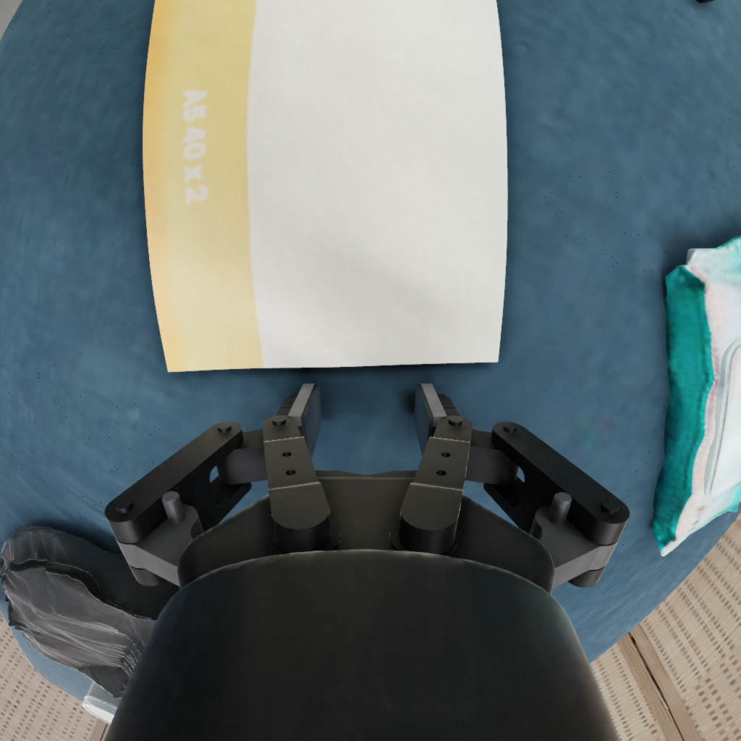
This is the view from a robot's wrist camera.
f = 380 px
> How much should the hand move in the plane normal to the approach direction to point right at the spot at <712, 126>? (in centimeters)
You'd move 20.4 cm right and 16.6 cm up.
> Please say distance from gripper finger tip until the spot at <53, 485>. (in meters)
0.242 m.
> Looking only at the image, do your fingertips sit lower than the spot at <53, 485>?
No.
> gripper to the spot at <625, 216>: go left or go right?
For the spot at <625, 216>, it's right.
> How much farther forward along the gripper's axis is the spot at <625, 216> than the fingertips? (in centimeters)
Roughly 1.0 cm.
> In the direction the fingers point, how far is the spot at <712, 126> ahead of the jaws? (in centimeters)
The spot at <712, 126> is 1.0 cm ahead.
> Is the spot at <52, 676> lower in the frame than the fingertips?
Yes.
